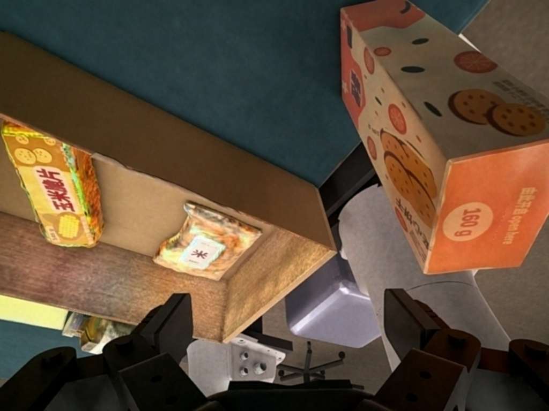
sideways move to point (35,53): 22.1 cm left
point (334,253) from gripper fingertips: 20.5 cm
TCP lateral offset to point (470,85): 8.6 cm right
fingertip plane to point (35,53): 15.4 cm
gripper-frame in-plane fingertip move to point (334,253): 5.4 cm right, 3.2 cm down
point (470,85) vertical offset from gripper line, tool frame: 10.1 cm up
